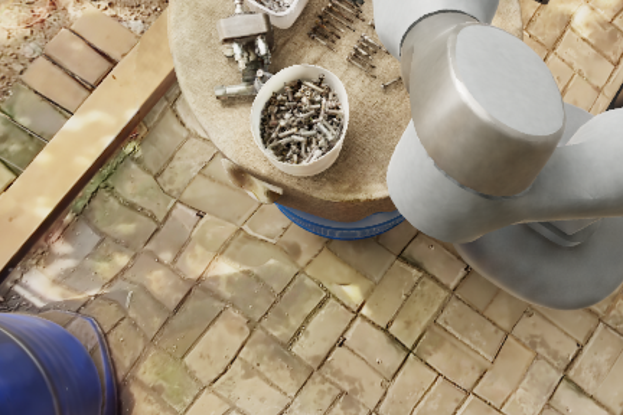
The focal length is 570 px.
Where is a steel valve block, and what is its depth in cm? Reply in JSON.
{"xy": [250, 43], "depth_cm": 88.3}
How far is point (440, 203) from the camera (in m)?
0.358
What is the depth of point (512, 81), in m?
0.339
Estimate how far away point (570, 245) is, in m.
1.541
